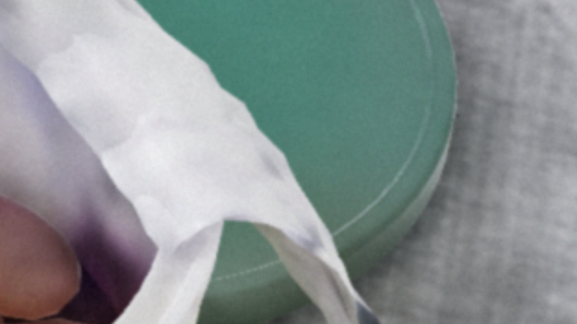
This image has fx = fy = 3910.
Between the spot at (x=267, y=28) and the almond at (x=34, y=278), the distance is 8.0 centimeters.
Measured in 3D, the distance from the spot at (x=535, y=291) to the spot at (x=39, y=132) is 7.5 centimeters.
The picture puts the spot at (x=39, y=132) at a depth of 41.7 centimeters.
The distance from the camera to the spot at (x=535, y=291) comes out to 46.3 centimeters.
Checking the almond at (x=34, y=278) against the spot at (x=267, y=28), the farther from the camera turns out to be the spot at (x=267, y=28).
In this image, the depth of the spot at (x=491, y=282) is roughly 46.3 centimeters.
